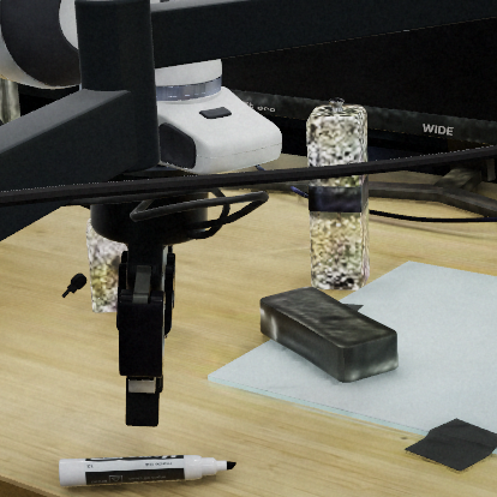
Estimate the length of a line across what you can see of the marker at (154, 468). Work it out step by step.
Real span ≈ 11.4 cm
Edges: (58, 473), (233, 465)
Span in the image = √((233 - 58)² + (473 - 465)²) = 175 px
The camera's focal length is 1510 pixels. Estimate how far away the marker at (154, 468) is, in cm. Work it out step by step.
Depth = focal length × real span / span in the image = 1510 × 11.4 / 175 = 98.4 cm
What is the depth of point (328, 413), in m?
1.07
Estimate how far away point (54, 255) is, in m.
1.44
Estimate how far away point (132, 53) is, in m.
0.51
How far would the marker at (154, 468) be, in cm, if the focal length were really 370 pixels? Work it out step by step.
Depth = focal length × real span / span in the image = 370 × 11.4 / 175 = 24.1 cm
